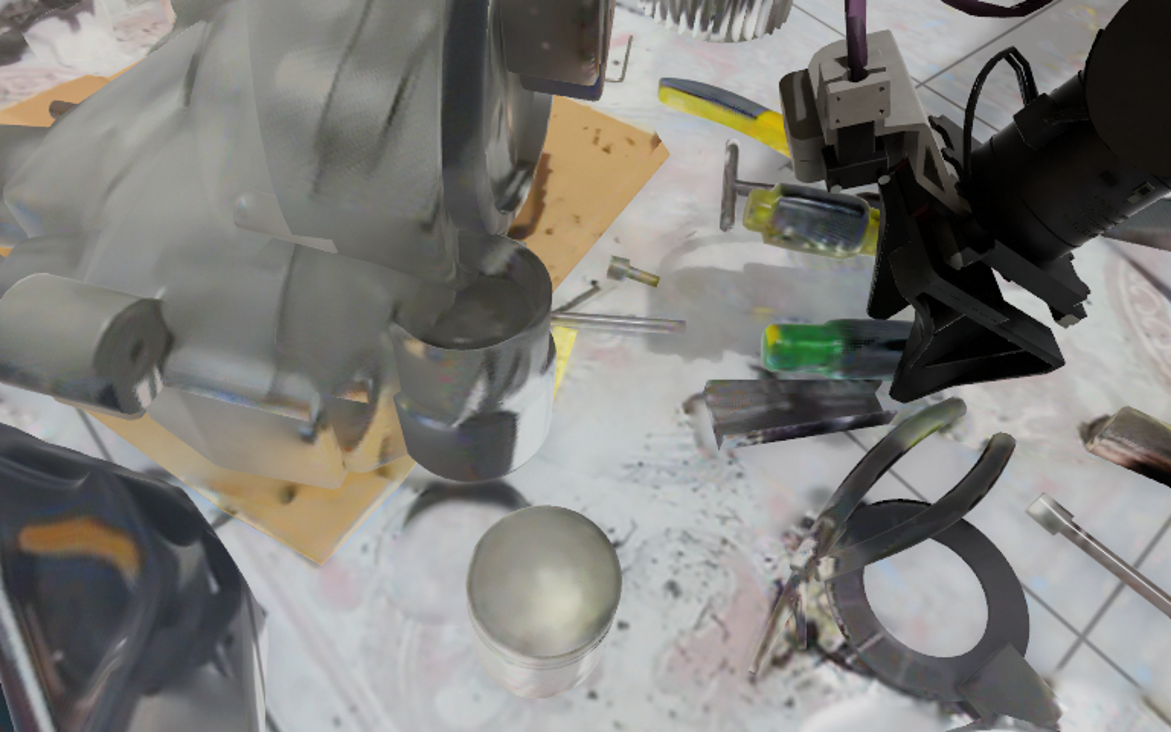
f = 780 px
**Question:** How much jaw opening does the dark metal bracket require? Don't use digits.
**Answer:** thirty-one millimetres

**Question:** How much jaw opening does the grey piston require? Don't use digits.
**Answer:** fifty-five millimetres

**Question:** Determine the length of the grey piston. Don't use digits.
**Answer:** seventy-eight millimetres

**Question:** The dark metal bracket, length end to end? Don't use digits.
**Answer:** ninety-five millimetres

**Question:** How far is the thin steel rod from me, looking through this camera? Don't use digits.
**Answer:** four hundred thirty-one millimetres

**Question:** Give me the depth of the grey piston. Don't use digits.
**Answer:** two hundred eighty-five millimetres

